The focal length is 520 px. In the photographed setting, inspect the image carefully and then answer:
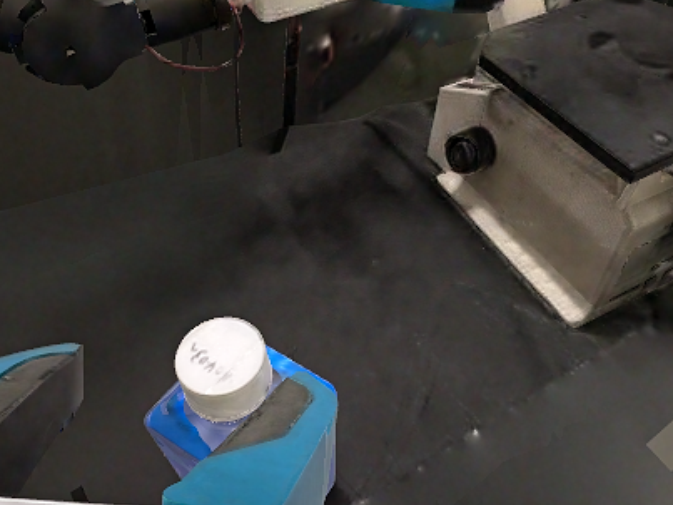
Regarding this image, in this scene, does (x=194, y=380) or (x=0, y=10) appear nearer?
(x=194, y=380)

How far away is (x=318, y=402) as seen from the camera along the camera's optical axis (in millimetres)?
160

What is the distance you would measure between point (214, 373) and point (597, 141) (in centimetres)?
28.2

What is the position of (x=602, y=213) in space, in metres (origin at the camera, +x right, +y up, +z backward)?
(0.207, 0.031, -0.402)

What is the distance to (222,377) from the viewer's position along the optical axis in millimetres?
219

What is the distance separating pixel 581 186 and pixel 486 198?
0.127 metres

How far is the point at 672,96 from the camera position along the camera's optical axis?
37.4cm

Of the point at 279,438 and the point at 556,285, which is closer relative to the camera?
the point at 279,438

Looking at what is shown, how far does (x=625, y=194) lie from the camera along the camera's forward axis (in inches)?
14.84

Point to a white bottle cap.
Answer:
(227, 355)

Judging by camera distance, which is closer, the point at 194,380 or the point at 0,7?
the point at 194,380

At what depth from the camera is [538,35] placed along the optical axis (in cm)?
42.9

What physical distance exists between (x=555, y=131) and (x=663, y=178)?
9.4cm

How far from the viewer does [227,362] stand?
0.224 metres

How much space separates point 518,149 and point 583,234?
96mm

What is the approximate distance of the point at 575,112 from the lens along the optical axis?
360mm

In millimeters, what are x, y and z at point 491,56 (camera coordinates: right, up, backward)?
(123, 156, -409)

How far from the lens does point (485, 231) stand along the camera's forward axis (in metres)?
0.522
